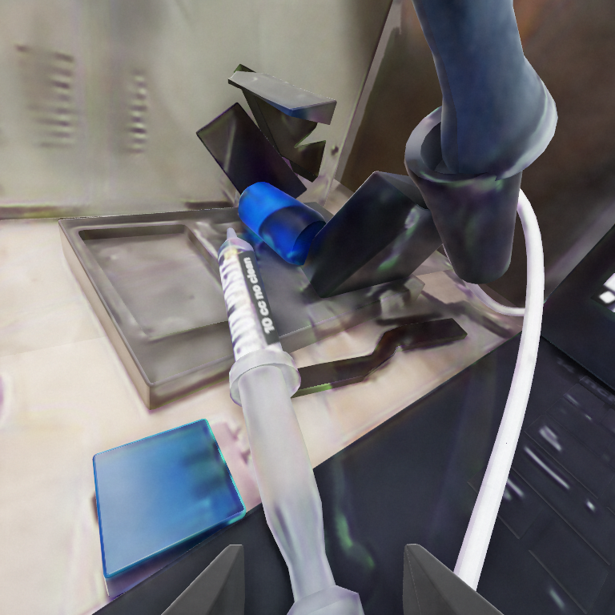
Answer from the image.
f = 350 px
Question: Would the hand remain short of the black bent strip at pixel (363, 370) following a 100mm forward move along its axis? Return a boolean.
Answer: False

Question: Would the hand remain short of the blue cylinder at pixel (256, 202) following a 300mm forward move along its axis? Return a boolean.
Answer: False

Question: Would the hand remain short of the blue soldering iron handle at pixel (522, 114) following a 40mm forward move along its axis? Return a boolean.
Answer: False

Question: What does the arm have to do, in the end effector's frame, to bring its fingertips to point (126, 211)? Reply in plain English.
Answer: The hand-frame displacement from the fingertips to point (126, 211) is 106mm left, 92mm up and 139mm forward.

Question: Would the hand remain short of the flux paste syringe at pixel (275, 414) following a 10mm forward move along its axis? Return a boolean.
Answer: True

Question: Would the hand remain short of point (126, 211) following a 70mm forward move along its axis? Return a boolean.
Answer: True

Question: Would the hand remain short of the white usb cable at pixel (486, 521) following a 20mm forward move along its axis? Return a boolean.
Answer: False

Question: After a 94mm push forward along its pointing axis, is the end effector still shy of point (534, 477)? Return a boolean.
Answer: False

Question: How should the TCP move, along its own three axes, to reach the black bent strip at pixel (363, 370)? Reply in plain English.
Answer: The hand-frame displacement from the fingertips to the black bent strip at pixel (363, 370) is 21mm right, 17mm up and 82mm forward.

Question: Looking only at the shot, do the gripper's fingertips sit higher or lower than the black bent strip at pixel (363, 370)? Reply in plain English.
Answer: The gripper's fingertips are lower in the shot.

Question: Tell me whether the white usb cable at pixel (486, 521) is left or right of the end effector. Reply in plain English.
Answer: For alignment with the white usb cable at pixel (486, 521), the direction of travel is right.

